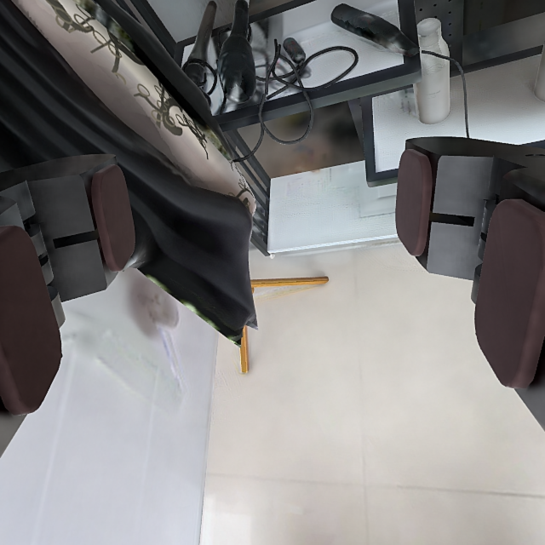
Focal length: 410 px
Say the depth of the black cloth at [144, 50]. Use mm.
Roughly 570 millimeters.

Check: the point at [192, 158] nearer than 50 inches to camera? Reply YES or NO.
YES

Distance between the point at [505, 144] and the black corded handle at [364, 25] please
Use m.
Around 0.782 meters, point to point.

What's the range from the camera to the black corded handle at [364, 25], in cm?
76.8 centimeters.

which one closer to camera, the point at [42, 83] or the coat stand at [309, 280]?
Going with the point at [42, 83].

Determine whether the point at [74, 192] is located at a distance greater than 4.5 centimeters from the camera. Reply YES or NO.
YES

